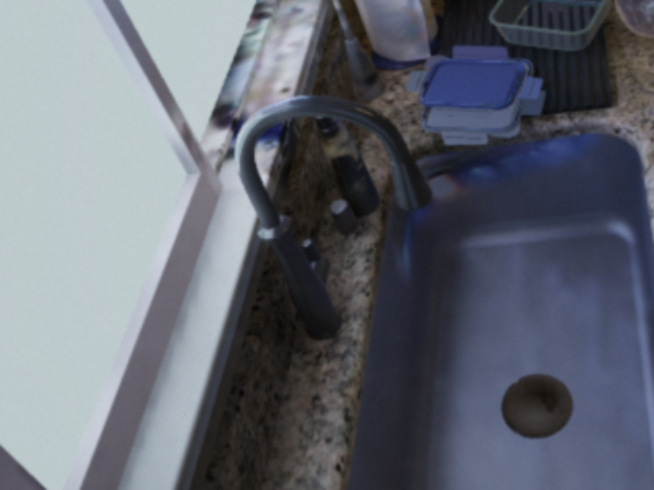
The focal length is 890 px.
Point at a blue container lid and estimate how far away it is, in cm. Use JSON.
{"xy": [487, 73], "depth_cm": 160.6}
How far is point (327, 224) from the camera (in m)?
1.478
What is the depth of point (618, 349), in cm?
141.5
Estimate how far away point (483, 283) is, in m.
1.595
